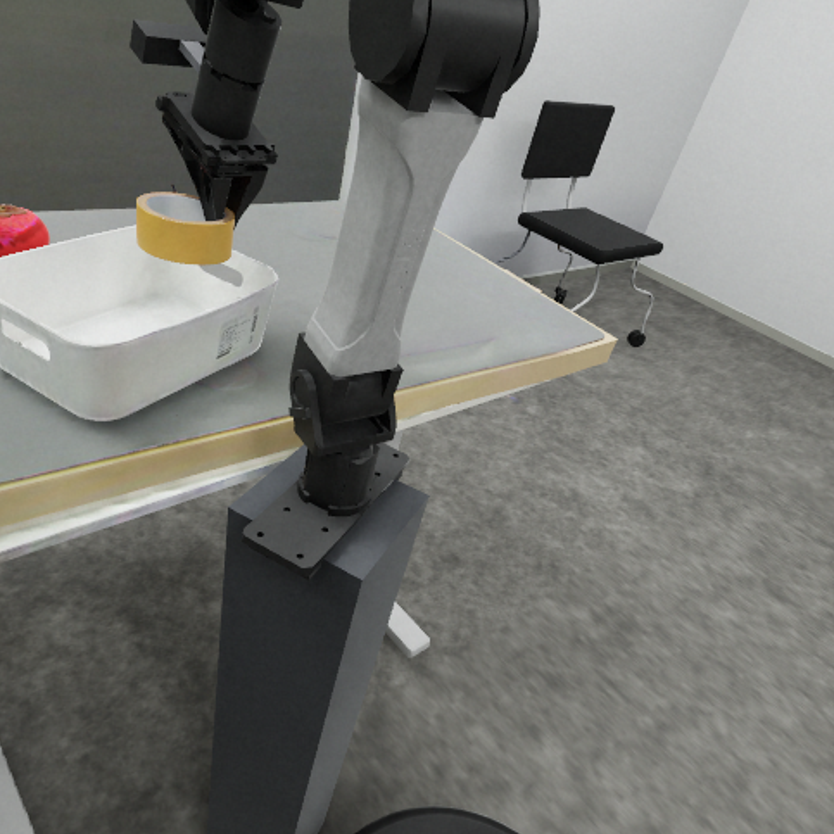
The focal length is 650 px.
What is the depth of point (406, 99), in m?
0.362
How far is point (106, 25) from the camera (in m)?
1.476
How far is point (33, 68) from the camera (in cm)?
144.1
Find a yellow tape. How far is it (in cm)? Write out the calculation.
Pixel: (176, 230)
Edge pixels: (136, 224), (232, 233)
Span in pixels = √((232 − 136)² + (233 − 224)²) = 96 px
Real span ≈ 9.2 cm
Depth = focal length × real span / span in pixels = 650 × 9.2 / 96 = 62.3 cm
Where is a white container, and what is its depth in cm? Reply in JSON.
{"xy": [118, 332], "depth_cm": 77.0}
